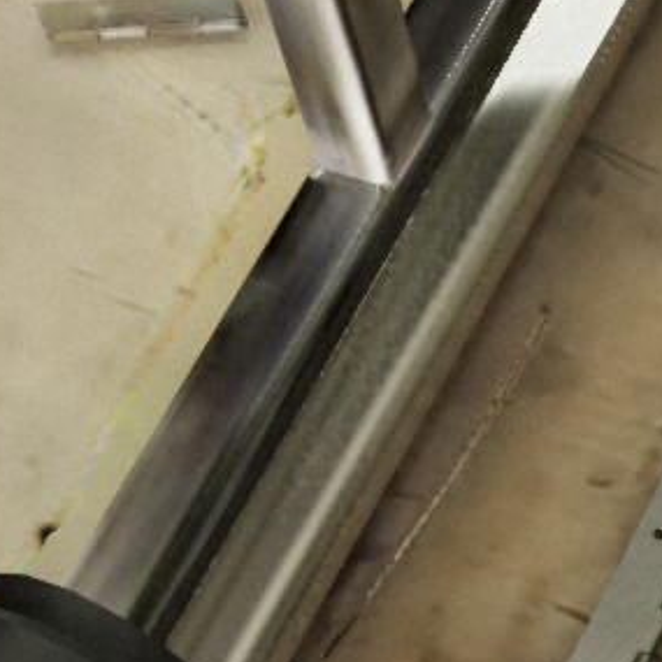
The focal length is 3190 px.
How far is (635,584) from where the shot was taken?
2.522 ft

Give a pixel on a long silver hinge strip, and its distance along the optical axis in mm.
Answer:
(639, 625), 763 mm

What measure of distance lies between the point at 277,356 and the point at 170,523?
0.052 meters

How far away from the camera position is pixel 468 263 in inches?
30.89

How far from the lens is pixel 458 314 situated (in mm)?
779

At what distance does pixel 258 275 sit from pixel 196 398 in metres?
0.038

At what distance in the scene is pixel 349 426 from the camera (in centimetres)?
76.3

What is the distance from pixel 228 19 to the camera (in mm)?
858

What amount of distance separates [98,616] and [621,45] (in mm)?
509

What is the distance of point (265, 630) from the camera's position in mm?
736

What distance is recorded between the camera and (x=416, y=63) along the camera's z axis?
0.790 metres

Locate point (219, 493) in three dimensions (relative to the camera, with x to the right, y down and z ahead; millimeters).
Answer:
(-27, 39, 763)

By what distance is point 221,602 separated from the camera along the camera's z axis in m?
0.740

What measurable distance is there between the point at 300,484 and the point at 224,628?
41 mm

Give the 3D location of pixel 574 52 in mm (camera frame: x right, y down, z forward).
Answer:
(62, -71, 815)
